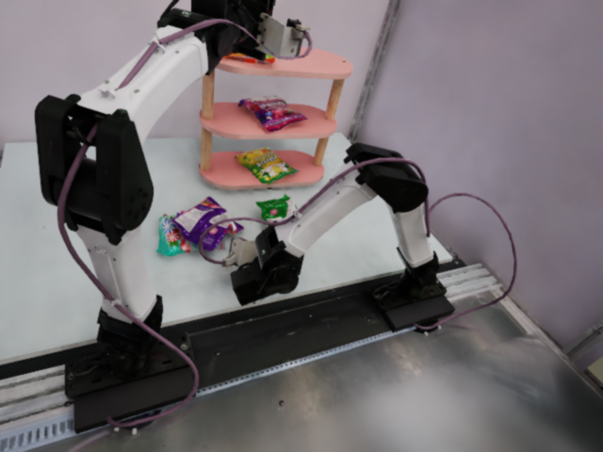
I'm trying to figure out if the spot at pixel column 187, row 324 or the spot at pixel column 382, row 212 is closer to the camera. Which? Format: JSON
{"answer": "spot at pixel column 187, row 324"}

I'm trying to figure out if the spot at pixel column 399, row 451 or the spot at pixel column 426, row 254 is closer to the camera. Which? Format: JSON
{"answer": "spot at pixel column 399, row 451"}

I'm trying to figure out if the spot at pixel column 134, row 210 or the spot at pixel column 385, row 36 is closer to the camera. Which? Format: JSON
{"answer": "spot at pixel column 134, row 210"}

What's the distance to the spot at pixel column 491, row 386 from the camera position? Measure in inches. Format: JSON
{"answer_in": 31.2}

